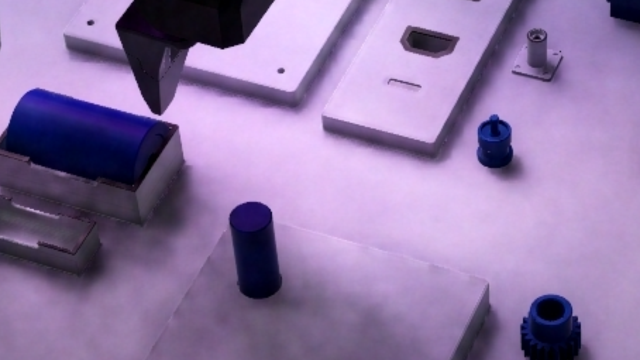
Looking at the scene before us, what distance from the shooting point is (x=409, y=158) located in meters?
0.87

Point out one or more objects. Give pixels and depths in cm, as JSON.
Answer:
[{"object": "blue peg", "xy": [244, 223], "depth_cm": 78.1}, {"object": "small blue stepped cylinder", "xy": [496, 144], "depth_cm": 85.1}, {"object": "small blue gear", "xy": [546, 316], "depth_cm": 79.1}, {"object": "large blue cylinder", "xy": [54, 132], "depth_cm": 84.9}]

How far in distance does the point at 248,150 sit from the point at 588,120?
13.9cm

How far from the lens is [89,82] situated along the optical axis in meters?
0.91

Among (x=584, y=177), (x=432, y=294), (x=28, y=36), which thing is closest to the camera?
(x=432, y=294)

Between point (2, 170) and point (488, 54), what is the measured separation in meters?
0.21

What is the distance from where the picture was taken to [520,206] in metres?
0.84

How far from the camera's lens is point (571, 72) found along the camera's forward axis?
2.939ft

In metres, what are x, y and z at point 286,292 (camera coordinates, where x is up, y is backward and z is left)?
(-0.042, -0.804, 0.012)

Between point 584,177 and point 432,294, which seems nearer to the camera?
point 432,294

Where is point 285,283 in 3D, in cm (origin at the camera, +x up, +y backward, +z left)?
(-3.9, -80.7, 1.3)

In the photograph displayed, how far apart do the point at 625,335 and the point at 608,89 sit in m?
0.13

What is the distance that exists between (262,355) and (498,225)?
0.12 meters

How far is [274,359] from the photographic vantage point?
78.2cm

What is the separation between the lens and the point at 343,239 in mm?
839

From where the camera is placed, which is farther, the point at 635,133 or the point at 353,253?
the point at 635,133

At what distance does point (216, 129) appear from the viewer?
887 millimetres

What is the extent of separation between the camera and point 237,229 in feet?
2.56
